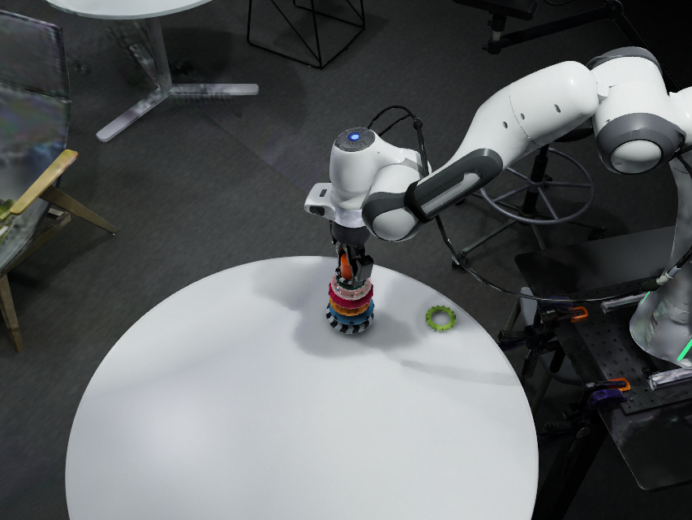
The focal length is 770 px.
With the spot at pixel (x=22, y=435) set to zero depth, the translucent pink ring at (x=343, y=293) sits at -1.10 m.
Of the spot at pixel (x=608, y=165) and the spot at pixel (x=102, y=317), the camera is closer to the spot at pixel (x=608, y=165).
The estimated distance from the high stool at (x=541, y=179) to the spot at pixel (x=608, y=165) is 1.98 m.
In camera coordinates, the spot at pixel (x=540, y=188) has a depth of 3.08 m.
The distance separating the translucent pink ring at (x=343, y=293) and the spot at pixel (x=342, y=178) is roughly 0.32 m.
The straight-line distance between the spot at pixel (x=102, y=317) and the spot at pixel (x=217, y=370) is 1.59 m.
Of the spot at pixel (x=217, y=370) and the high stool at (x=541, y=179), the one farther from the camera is the high stool at (x=541, y=179).
